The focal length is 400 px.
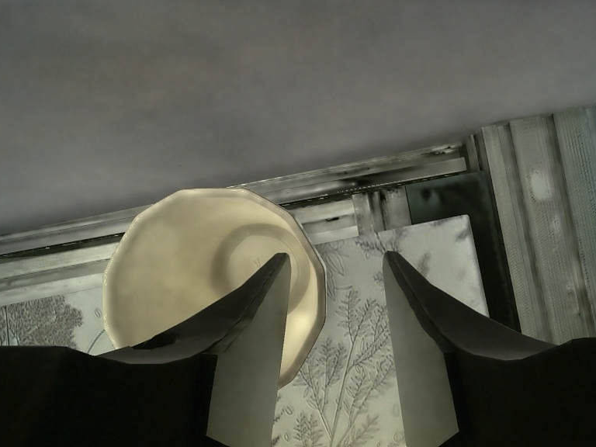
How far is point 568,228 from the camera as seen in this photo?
0.258m

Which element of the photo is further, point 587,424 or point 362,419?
point 362,419

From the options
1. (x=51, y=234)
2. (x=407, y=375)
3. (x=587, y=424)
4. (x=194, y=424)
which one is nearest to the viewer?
(x=587, y=424)

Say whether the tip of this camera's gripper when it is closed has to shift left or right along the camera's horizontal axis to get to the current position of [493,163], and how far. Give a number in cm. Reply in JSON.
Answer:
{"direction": "right", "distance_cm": 11.7}

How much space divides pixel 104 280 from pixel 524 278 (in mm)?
243

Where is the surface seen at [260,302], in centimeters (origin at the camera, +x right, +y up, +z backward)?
(-0.9, -1.9, -9.9)

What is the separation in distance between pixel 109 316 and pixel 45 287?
0.573ft

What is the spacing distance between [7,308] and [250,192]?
223mm

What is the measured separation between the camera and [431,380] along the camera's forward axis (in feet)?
0.246

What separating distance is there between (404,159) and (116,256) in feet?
0.730

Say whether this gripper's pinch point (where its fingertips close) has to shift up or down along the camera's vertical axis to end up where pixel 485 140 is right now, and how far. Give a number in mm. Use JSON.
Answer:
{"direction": "up", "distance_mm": 63}

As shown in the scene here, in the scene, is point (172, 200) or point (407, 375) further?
point (172, 200)

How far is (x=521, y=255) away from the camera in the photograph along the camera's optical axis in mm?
252

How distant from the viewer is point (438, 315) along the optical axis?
8.4 cm

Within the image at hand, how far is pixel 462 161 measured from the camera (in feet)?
0.957

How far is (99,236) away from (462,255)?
264 mm

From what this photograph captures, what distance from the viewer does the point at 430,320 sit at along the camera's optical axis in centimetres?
8.2

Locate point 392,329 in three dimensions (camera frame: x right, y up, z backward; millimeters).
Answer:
(31, -35, -130)

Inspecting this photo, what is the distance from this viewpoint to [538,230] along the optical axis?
0.825ft

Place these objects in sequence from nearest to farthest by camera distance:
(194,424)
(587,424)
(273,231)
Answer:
(587,424)
(194,424)
(273,231)

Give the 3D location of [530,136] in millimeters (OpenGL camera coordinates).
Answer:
(155, 58, -253)

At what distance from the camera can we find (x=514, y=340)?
0.217ft

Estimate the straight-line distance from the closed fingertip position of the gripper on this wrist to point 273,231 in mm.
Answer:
113

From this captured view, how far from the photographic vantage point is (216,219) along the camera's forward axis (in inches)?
8.31

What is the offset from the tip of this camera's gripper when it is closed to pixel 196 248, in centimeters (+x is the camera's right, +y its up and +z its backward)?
(-6.8, -0.6, -7.9)

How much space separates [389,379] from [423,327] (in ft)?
0.635

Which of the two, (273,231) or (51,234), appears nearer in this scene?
(273,231)
